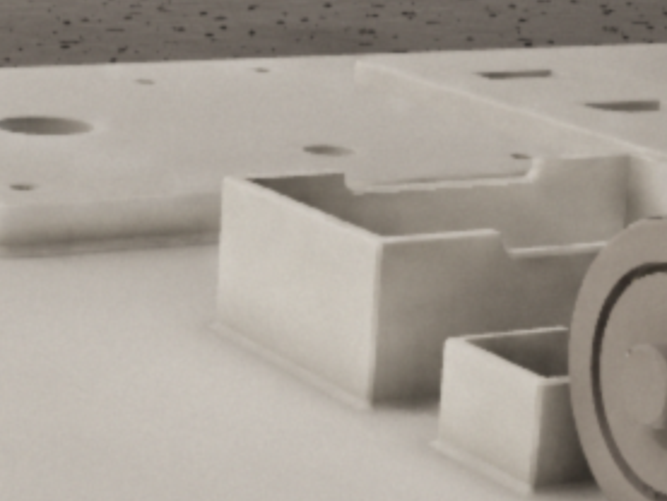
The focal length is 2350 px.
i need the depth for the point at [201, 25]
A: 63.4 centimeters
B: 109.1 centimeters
A
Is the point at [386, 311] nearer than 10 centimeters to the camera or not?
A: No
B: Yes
A
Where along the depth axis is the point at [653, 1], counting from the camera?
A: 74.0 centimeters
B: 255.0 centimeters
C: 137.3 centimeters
A
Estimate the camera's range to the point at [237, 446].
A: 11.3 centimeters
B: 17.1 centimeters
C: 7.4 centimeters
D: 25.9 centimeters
D
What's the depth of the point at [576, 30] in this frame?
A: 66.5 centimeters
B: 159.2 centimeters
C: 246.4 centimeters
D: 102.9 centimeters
A
